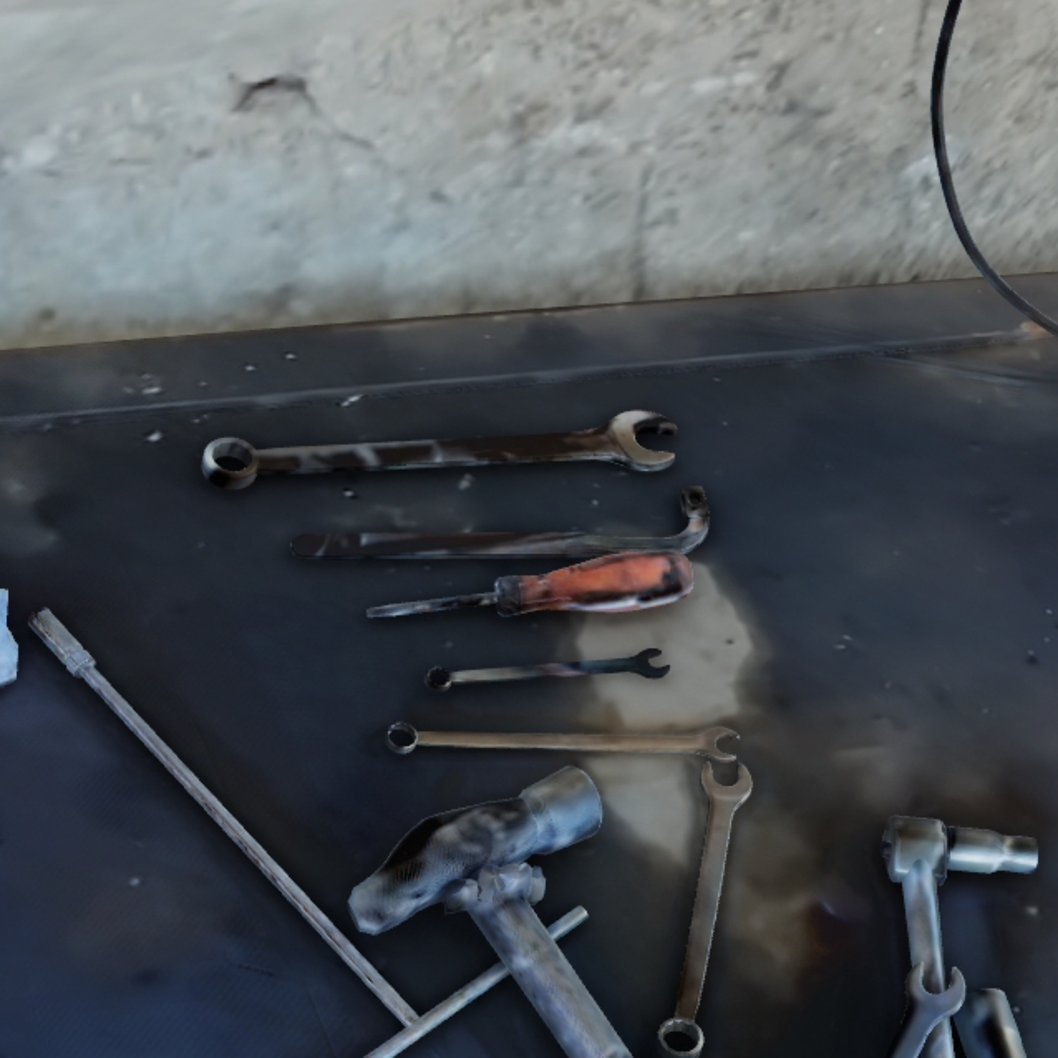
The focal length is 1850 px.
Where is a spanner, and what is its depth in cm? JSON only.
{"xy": [710, 853], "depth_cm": 88.5}
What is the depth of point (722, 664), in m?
0.972
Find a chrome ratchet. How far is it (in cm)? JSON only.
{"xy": [919, 858], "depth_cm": 87.7}
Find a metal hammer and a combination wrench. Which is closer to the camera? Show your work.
Metal hammer: pixel (443, 868), depth: about 82.8 cm
Combination wrench: pixel (460, 451), depth: about 105.0 cm
Depths: 82.8 < 105.0
Answer: metal hammer
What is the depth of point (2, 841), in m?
0.858
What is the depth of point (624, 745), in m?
0.925
